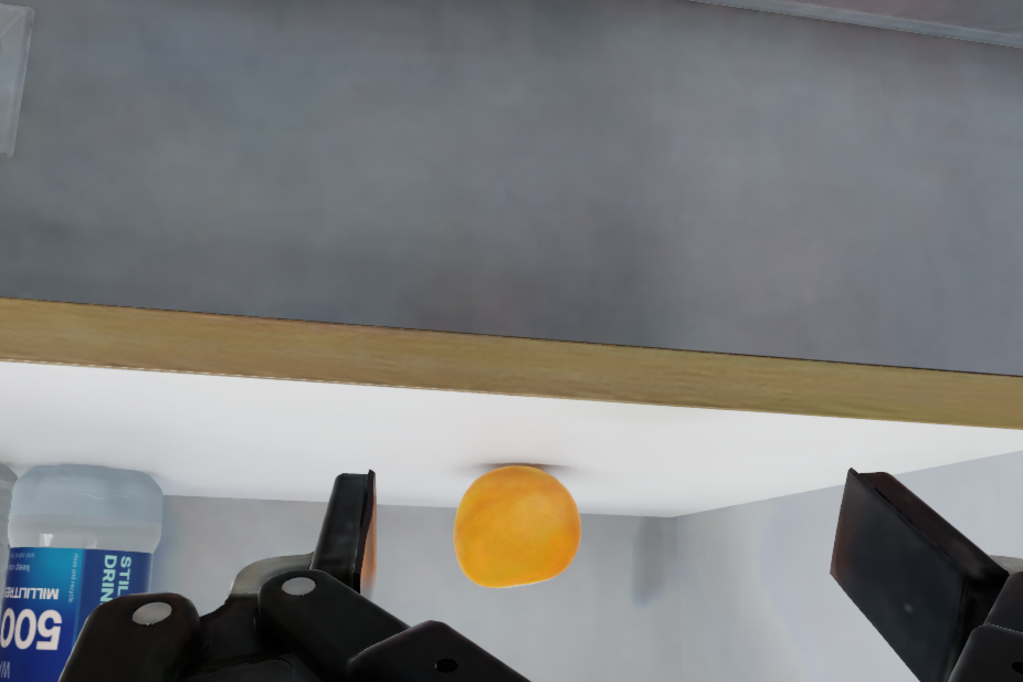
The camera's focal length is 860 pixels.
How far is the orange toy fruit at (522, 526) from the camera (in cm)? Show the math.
Actual span ~ 5.3 cm
Opposite edges: (454, 526), (581, 526)
Span in pixels = 581 - 454 = 127 px
Distance from the camera = focal length * actual span / span in pixels = 860 * 5.3 / 127 = 35.9 cm
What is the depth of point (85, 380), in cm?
24.6
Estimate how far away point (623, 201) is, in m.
0.649
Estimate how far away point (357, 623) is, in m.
0.106
